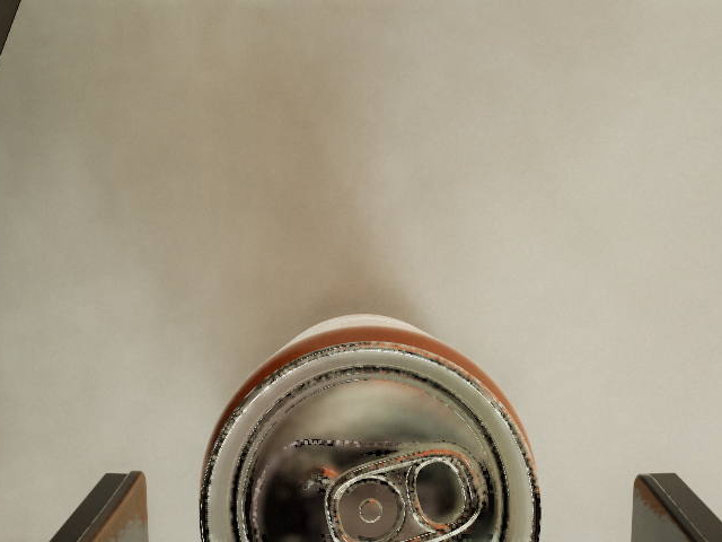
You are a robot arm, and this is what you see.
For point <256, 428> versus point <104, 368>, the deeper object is point <104, 368>.
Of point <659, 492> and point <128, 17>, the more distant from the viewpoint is point <128, 17>.
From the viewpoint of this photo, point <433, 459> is 0.141 metres away.
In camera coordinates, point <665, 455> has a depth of 0.242 metres.
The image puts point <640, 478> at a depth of 0.152 metres.
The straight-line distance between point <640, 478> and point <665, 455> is 0.098 metres.
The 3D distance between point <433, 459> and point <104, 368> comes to 0.129 metres.
